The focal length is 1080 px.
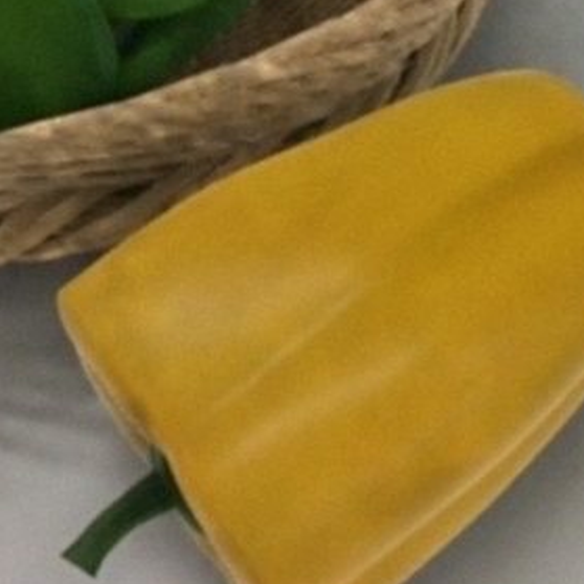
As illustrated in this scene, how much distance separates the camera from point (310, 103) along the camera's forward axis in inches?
7.50

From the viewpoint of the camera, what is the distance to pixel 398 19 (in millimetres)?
177

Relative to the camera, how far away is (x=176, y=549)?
0.186 metres

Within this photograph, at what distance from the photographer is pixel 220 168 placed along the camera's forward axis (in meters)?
0.195

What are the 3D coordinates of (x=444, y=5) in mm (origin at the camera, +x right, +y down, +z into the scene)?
(27, -51, 189)

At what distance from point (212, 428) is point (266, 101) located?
0.207 feet

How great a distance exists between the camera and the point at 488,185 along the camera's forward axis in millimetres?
155

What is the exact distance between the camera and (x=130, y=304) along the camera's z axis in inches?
5.83

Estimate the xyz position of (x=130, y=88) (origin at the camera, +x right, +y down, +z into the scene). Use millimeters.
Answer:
(-28, -35, 189)

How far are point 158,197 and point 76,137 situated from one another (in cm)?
3.0

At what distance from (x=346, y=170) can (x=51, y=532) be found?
0.277 ft

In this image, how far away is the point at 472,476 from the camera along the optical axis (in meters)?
0.146

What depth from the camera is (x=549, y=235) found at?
0.487 ft

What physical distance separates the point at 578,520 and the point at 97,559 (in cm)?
7.6
